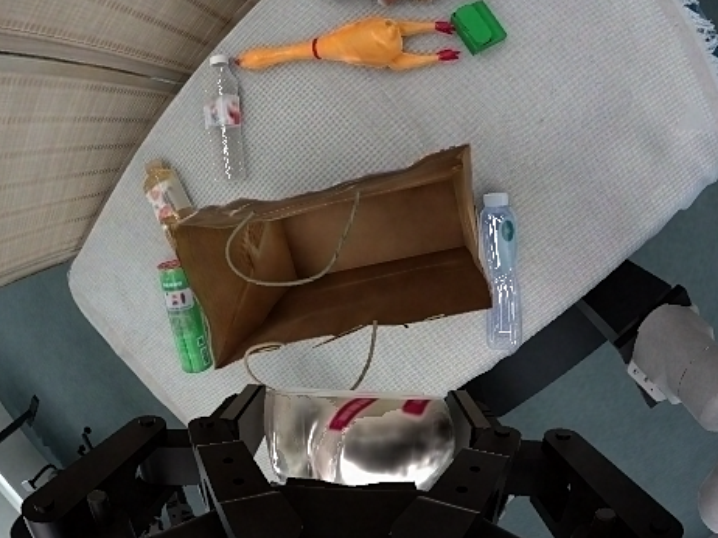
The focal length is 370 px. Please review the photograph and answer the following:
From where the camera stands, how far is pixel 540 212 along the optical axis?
512 millimetres

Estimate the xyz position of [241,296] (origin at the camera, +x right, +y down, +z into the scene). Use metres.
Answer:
(-0.136, 0.032, 0.412)

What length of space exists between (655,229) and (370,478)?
629mm

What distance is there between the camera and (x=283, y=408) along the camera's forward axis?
13.1 cm

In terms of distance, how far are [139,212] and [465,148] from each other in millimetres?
619

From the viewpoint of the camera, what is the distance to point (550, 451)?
0.284 ft

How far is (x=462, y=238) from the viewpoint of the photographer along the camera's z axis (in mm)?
543

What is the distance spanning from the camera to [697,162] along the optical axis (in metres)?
0.431

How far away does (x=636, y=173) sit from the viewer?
463 millimetres

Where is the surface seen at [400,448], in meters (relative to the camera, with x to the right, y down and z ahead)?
(0.014, 0.064, 0.121)

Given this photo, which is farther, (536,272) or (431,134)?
(536,272)

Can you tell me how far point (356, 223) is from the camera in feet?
1.842

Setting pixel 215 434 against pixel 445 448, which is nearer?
pixel 215 434

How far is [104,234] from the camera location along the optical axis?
650 mm

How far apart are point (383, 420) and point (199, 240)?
292mm

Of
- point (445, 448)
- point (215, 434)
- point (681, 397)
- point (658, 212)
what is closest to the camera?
point (215, 434)

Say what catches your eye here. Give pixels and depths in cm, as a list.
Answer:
- clear bottle (221, 120): 49.6 cm
- green block (471, 16): 39.7 cm
- brown paper bag (389, 218): 55.2 cm
- orange rubber chicken (383, 33): 41.7 cm

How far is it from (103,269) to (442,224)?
70.2 cm
